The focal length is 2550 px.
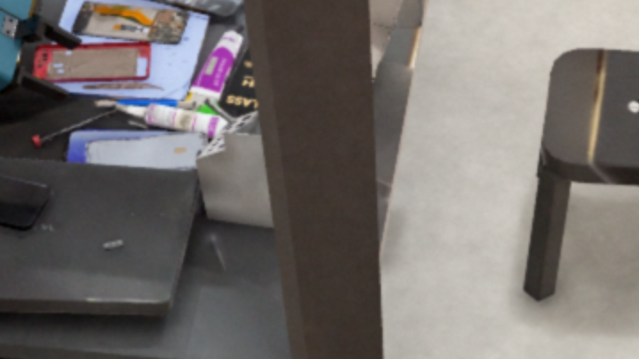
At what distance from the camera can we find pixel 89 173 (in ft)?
10.115

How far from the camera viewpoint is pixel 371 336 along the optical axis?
273.4cm

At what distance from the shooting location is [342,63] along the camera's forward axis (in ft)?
8.136

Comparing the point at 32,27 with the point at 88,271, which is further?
the point at 32,27

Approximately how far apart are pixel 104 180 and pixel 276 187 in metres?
0.502

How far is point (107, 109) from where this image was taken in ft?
10.652

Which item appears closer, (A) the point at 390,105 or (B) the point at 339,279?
(B) the point at 339,279

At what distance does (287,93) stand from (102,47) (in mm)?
864

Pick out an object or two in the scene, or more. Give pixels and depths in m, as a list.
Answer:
- purple white glue tube (212, 79): 3.273 m
- light blue rectangular sheet (171, 77): 3.281 m

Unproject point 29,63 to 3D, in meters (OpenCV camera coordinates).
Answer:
(-0.379, -0.152, 3.320)

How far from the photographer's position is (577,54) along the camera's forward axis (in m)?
3.711

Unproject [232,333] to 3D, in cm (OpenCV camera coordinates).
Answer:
(-10.1, 17.8, 294.3)

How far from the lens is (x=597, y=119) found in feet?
11.816

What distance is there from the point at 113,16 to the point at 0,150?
11.17 inches

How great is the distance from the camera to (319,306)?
8.871 feet

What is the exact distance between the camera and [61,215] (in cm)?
302.7

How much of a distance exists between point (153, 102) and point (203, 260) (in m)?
0.292

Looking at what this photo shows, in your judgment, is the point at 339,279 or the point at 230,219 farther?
the point at 230,219
